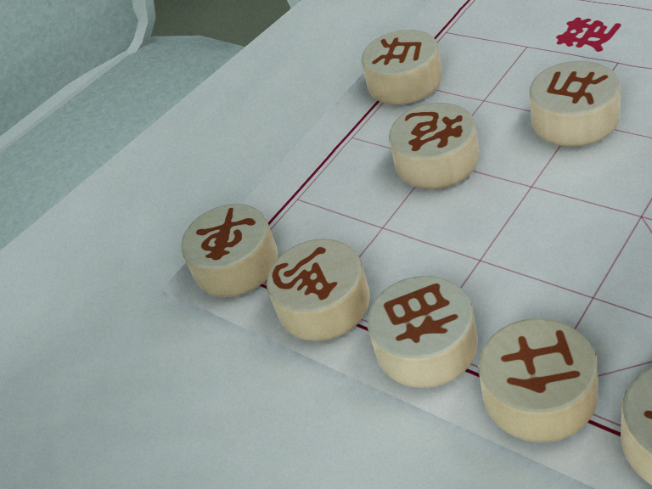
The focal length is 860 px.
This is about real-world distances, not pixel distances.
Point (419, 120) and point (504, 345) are 8 cm apart.
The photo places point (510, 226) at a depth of 23 cm.
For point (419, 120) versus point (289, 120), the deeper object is point (289, 120).
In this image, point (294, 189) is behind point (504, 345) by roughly 7 cm.
